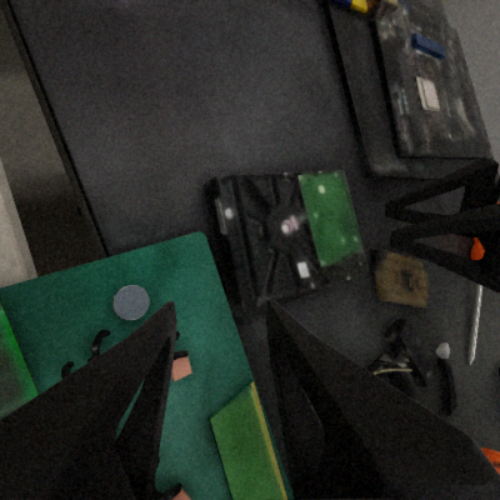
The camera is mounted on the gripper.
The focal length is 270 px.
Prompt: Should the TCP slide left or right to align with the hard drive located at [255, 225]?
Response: That's right.

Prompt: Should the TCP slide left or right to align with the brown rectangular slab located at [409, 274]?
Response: That's right.

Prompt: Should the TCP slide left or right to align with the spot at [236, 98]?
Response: That's right.

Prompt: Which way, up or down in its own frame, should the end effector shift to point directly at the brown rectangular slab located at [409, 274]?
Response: Move the gripper down.

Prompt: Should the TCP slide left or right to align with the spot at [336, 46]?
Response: That's right.

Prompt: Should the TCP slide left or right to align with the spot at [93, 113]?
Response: That's left.

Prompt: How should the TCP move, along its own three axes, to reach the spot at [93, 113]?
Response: Shift 0.082m left, 0.075m up and 0.102m forward.

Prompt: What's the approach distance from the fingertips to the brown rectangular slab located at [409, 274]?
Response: About 0.163m along the axis.

